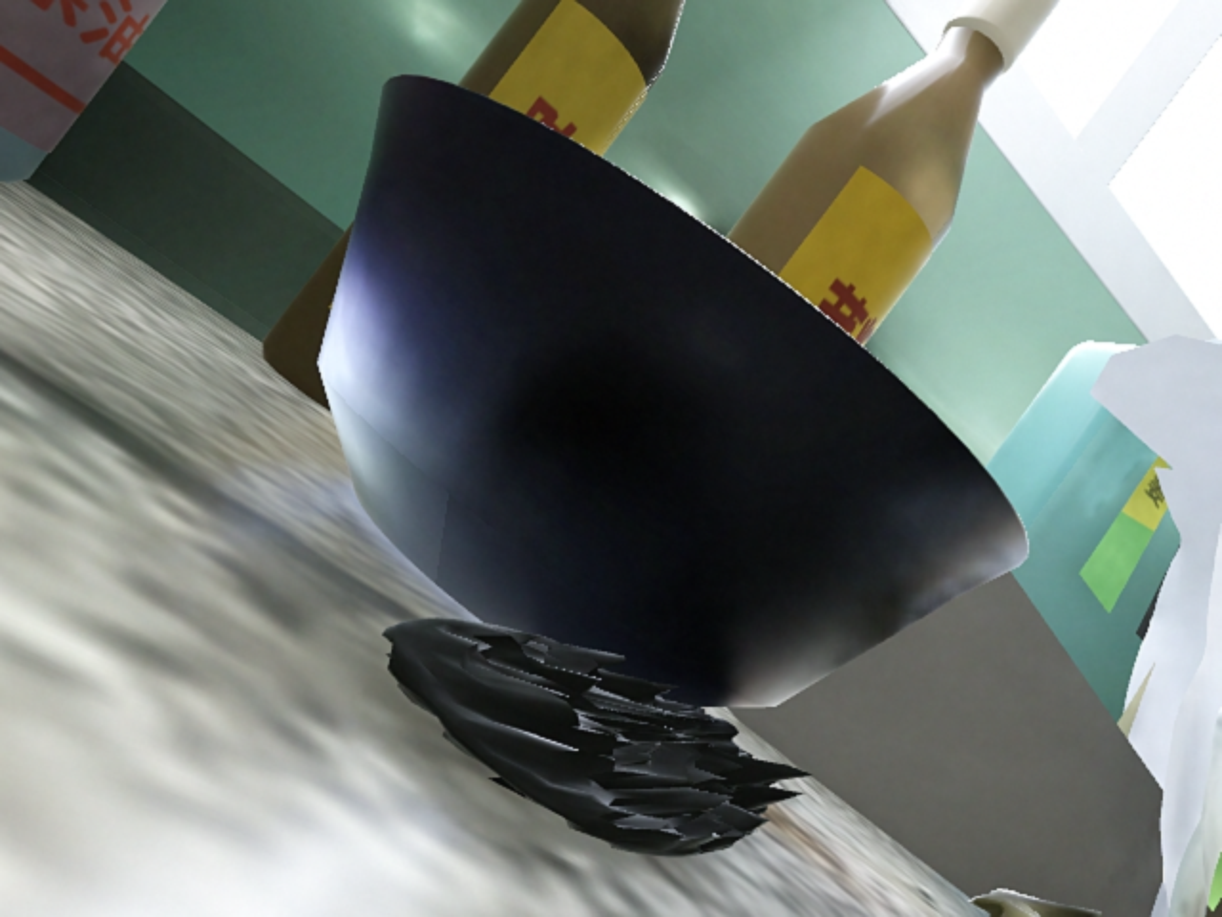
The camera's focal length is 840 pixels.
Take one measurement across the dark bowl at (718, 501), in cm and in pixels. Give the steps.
Real span: about 14.9 cm
Edge pixels: (349, 238), (883, 639)
Span in pixels = sqrt((883 - 349)^2 + (639 - 238)^2) = 668 px
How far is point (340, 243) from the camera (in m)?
0.32
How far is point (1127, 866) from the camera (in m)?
0.30
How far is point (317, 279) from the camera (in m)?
0.32
